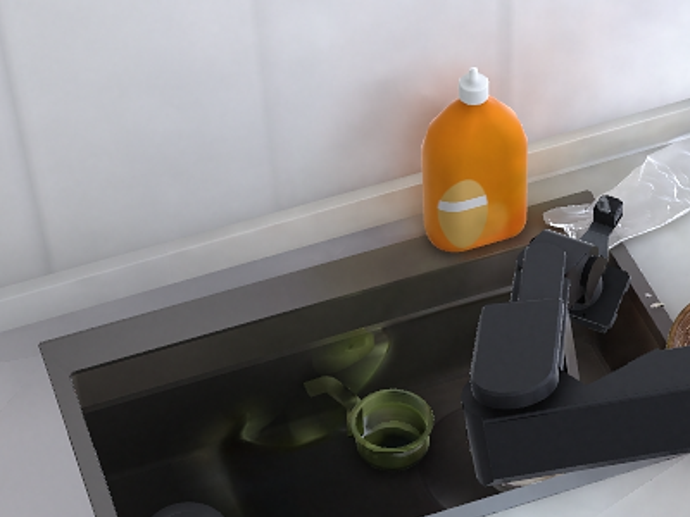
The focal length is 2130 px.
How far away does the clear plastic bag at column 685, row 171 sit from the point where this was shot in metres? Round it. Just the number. 2.8
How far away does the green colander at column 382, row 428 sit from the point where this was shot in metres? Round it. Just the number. 2.7
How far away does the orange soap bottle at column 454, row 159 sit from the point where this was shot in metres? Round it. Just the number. 2.6
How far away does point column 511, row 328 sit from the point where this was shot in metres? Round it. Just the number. 2.0
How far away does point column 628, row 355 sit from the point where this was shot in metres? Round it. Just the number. 2.7
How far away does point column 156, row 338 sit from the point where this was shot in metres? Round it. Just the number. 2.6
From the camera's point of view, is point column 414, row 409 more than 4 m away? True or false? false
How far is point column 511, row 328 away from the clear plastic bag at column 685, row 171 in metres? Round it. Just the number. 0.8
